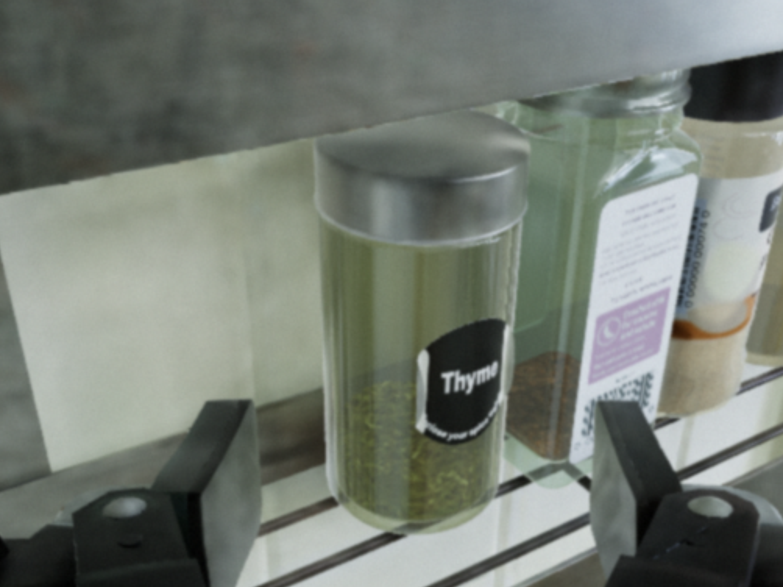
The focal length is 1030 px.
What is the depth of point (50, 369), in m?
0.224
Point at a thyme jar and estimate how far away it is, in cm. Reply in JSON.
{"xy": [415, 220], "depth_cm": 19.6}
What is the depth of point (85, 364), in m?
0.228
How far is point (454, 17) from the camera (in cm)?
14.0
